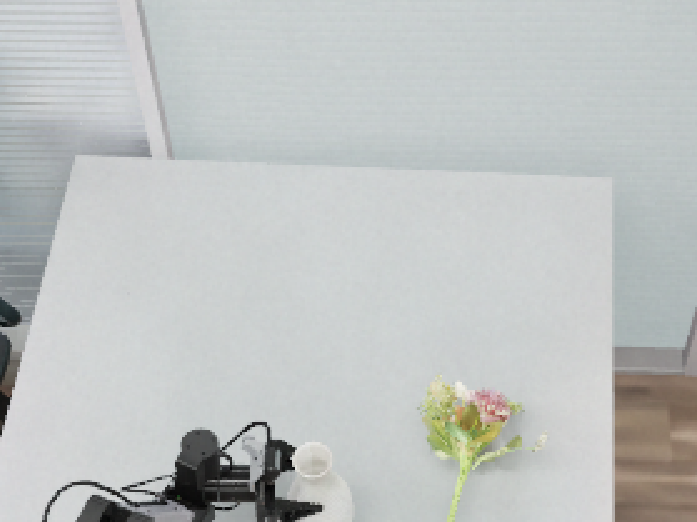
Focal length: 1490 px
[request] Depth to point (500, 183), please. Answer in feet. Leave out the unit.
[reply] 9.1
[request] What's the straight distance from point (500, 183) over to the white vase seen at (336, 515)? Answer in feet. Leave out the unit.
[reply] 2.6
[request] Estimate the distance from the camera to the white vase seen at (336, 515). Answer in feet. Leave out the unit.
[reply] 7.4
